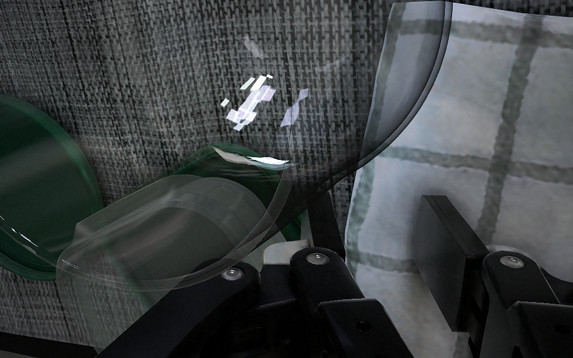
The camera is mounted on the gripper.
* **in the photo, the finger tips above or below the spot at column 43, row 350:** Above
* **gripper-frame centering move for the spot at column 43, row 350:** Left by 144 mm, down by 118 mm
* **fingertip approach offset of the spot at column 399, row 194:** 6 mm
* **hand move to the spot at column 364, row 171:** Left by 0 mm, up by 12 mm, forward by 12 mm
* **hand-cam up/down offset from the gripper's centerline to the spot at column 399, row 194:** Up by 6 mm
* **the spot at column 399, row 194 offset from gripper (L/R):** Right by 9 mm
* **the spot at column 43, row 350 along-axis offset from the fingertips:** 99 mm
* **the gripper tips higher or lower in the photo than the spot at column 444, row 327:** Higher
